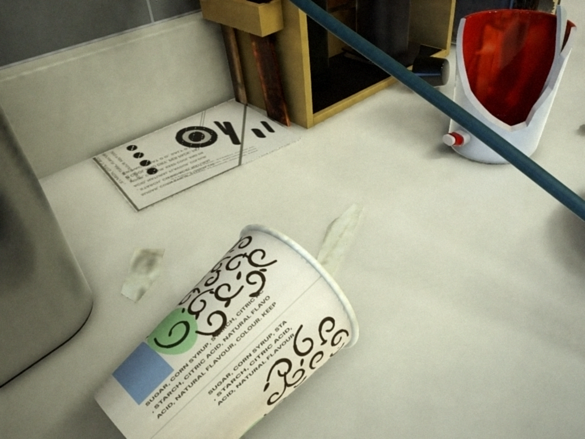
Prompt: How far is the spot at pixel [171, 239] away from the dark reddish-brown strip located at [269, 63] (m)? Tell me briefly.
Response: 0.210 metres

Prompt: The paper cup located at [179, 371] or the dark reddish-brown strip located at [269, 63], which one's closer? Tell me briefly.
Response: The paper cup is closer.

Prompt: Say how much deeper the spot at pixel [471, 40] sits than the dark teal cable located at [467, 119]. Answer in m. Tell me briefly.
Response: 0.159 metres.

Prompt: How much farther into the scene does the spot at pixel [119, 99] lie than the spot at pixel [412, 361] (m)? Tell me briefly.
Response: Estimated 0.202 metres.

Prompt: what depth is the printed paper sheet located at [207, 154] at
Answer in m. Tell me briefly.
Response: 0.475 metres from the camera.

